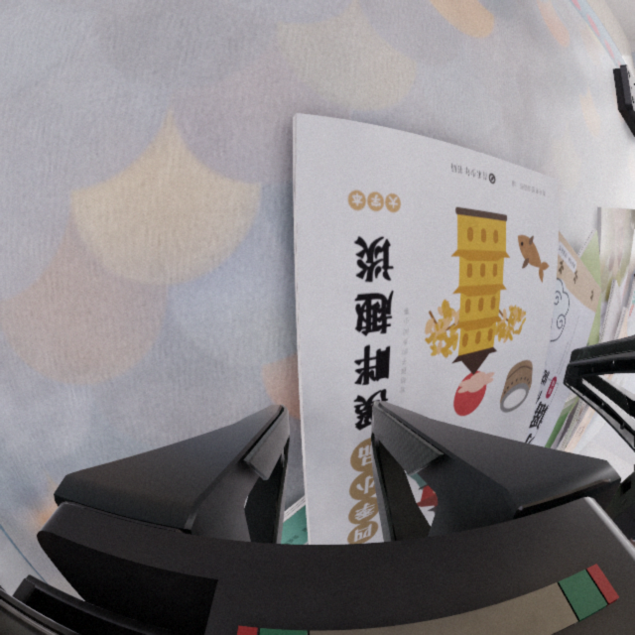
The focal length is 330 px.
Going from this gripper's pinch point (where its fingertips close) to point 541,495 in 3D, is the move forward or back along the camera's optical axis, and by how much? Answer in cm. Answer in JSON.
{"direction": "back", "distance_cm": 7.7}

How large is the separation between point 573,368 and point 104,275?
9.17 inches

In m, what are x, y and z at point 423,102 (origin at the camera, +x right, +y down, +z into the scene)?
(0.048, -0.098, 0.123)

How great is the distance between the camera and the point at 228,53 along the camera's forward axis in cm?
8.6

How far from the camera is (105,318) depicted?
9.7 centimetres

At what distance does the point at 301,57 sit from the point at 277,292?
0.092 metres

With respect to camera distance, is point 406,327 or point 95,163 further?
point 406,327

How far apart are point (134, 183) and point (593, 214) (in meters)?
0.362

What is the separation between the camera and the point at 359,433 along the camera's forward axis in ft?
0.448

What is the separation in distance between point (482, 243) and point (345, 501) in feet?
0.465

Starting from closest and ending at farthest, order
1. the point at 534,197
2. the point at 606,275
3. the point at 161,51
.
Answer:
the point at 161,51 → the point at 534,197 → the point at 606,275

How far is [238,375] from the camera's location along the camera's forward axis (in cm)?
12.5

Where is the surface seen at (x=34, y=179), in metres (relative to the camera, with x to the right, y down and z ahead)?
(-0.092, -0.045, 0.072)

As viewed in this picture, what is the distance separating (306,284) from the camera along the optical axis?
11.4 cm

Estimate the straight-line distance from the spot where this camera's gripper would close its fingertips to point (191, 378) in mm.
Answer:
55

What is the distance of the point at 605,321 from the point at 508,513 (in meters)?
0.394

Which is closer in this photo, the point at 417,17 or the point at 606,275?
the point at 417,17

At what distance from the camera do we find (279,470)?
0.293 ft

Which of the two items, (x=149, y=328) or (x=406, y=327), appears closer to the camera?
(x=149, y=328)

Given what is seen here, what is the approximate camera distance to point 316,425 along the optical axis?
0.418 ft

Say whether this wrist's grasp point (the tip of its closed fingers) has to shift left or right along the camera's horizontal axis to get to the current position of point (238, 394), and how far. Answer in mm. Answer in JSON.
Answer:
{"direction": "left", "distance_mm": 36}

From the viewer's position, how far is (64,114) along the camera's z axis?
0.070 m

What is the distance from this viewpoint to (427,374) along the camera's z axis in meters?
0.144

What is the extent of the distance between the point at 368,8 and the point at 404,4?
2.4 centimetres

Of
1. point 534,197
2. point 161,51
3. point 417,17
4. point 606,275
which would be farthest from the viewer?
point 606,275

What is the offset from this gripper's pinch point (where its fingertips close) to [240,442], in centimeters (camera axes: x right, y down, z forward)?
(-1.9, -1.3, -4.9)

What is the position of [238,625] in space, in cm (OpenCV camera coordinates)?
(-0.6, 2.4, 1.7)
